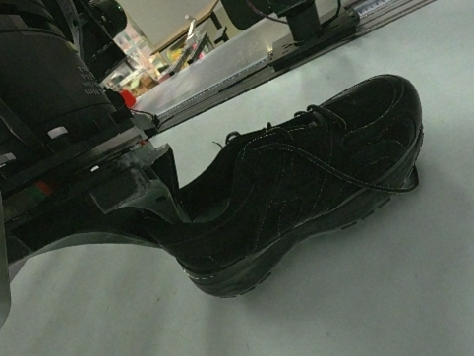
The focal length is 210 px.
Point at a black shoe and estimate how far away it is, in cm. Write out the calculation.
Location: (264, 196)
Endpoints: (175, 256), (420, 101)
Apparent span = sqrt((420 - 175)^2 + (256 - 101)^2) = 290 px
True span ≈ 24.0 cm
Distance = focal length * true span / apparent span = 210 * 24.0 / 290 = 17.4 cm
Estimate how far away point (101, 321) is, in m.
0.315
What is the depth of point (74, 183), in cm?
8.0
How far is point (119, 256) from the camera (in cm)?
39.1
